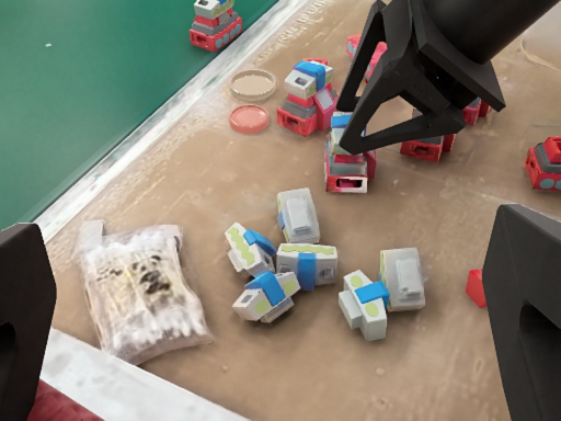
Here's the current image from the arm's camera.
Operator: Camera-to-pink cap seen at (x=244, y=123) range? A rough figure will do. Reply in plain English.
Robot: Looks like 0.50m.
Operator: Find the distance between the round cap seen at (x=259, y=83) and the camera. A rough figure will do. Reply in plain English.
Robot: Its depth is about 0.54m.
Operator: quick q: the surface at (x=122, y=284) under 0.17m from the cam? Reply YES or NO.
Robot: NO.
